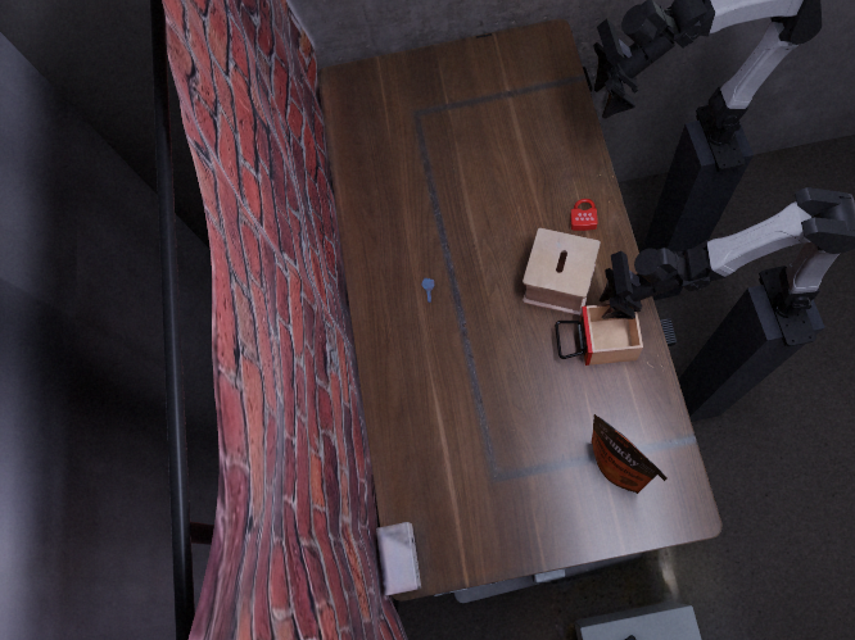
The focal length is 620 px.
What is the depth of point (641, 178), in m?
2.621
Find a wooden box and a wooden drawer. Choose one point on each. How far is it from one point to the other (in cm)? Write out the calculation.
Wooden box: at (562, 281), depth ≈ 142.0 cm
Wooden drawer: at (600, 345), depth ≈ 148.1 cm
Offset in the image plane ≈ 17.3 cm
Depth offset = 148.1 - 142.0 = 6.1 cm
Total distance = sqrt(offset in the image plane^2 + depth offset^2) = sqrt(17.3^2 + 6.1^2) = 18.3 cm
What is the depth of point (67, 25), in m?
1.544
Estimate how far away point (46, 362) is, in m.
1.455
